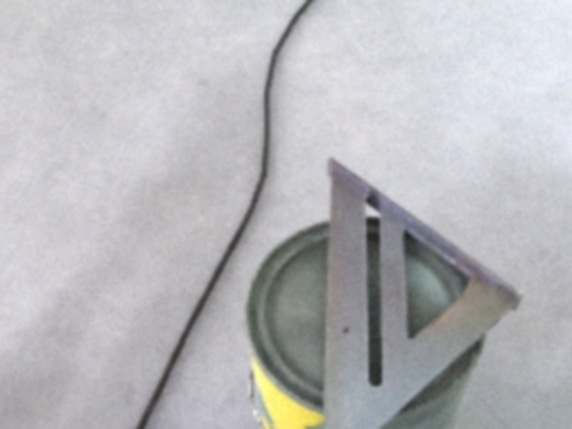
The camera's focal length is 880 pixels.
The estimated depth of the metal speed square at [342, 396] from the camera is 57 centimeters.
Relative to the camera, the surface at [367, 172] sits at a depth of 100 centimeters.
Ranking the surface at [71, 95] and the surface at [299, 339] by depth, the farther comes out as the surface at [71, 95].
